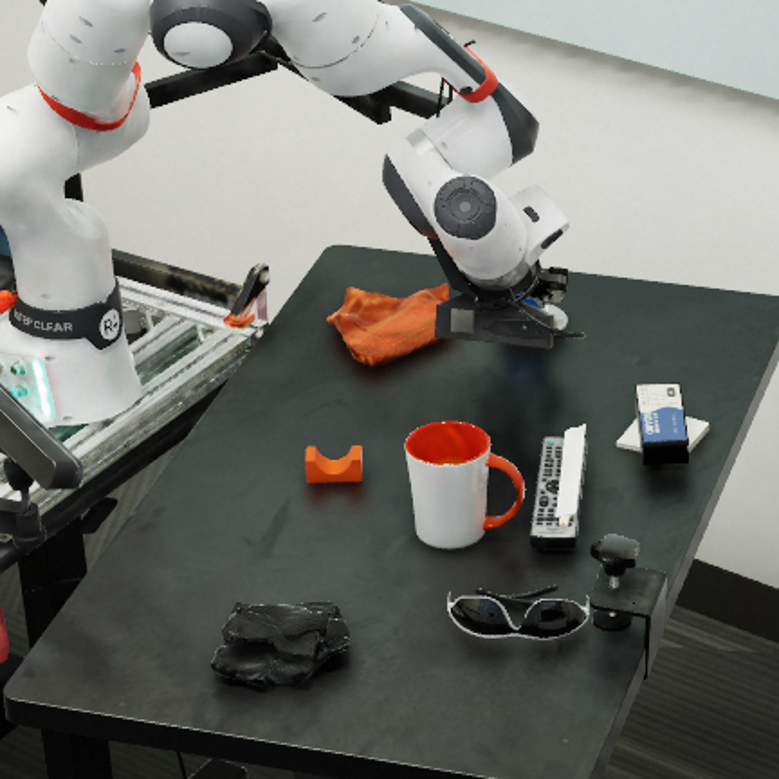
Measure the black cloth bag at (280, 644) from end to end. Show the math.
Actual span ≈ 13.3 cm
Opposite edges: (220, 645), (349, 643)
Apparent span = √((349 − 220)² + (645 − 643)²) = 129 px
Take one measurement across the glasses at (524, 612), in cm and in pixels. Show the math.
Actual span ≈ 13.9 cm
Opposite edges: (451, 616), (587, 610)
Apparent span = √((587 − 451)² + (616 − 610)²) = 136 px
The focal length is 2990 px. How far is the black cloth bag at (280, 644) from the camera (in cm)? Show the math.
Distance from the camera = focal length × actual span ÷ apparent span = 2990 × 13.3 ÷ 129 = 308.3 cm
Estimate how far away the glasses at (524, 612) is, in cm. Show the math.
Distance from the camera = focal length × actual span ÷ apparent span = 2990 × 13.9 ÷ 136 = 305.6 cm
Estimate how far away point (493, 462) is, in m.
3.13
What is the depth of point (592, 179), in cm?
424.7
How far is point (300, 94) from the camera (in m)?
4.54
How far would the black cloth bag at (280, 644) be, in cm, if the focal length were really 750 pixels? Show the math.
Distance from the camera = focal length × actual span ÷ apparent span = 750 × 13.3 ÷ 129 = 77.3 cm
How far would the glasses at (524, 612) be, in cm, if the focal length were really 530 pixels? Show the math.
Distance from the camera = focal length × actual span ÷ apparent span = 530 × 13.9 ÷ 136 = 54.2 cm
